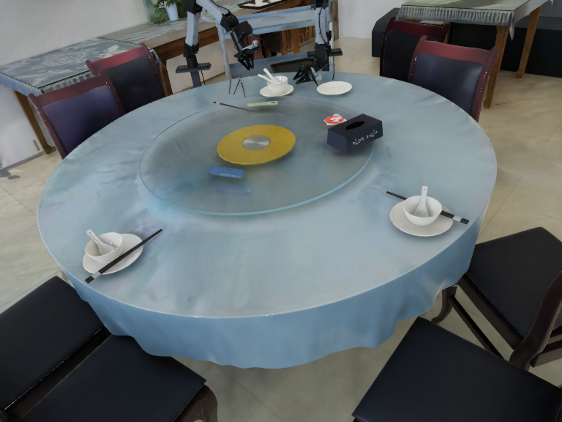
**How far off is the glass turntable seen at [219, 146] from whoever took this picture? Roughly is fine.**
Somewhere near 1.7 m.

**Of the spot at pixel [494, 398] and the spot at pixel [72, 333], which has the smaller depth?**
The spot at pixel [494, 398] is closer.

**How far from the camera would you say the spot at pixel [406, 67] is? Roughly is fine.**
Close to 2.7 m.

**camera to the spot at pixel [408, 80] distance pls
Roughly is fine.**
It's about 2.4 m away.

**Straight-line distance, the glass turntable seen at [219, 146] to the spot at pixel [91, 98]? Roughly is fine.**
I get 1.1 m.

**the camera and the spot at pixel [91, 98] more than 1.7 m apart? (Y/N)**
Y

